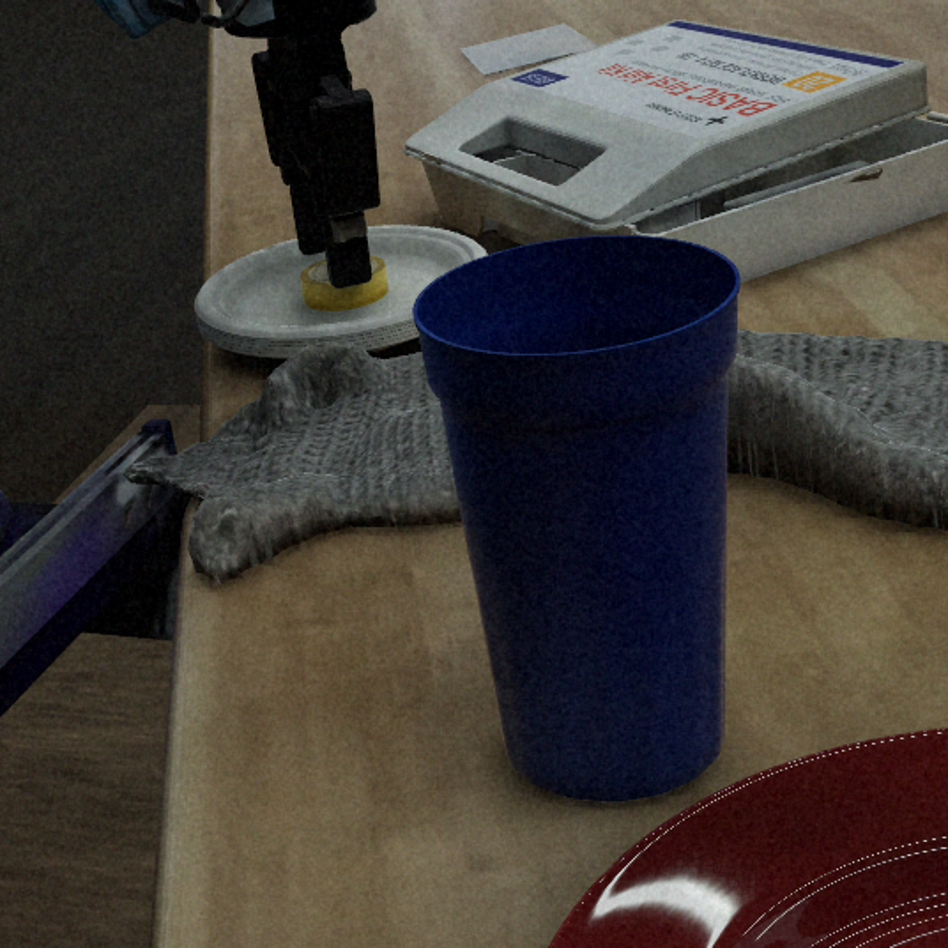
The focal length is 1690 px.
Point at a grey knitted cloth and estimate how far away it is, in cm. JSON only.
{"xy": [911, 462], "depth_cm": 60.1}
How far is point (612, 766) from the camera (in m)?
0.488
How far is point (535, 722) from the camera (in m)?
0.493
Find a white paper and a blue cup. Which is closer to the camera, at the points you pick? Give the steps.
White paper: at (489, 64), depth ~ 132.3 cm
Blue cup: at (542, 338), depth ~ 50.5 cm
Depths: 50.5 < 132.3
Closer: blue cup
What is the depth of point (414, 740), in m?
0.542
